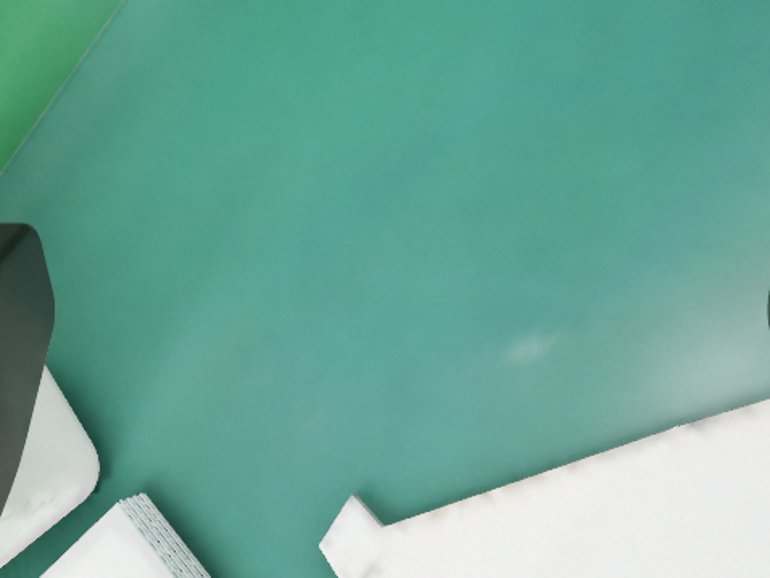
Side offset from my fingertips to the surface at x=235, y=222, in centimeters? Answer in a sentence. The lateral shift required before the jaws line up with the surface at x=235, y=222 is 3.8cm to the left.
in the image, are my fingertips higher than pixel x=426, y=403 Yes.
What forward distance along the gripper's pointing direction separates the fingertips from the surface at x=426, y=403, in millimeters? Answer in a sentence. Counting only the direction the gripper points, the surface at x=426, y=403 is ahead of the jaw tips by 73mm.
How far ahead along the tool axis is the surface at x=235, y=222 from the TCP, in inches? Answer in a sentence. Counting only the direction the gripper points, the surface at x=235, y=222 is ahead of the jaw tips by 4.0in.
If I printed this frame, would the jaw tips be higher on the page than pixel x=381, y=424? Yes.
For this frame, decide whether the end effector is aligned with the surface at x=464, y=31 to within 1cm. No.
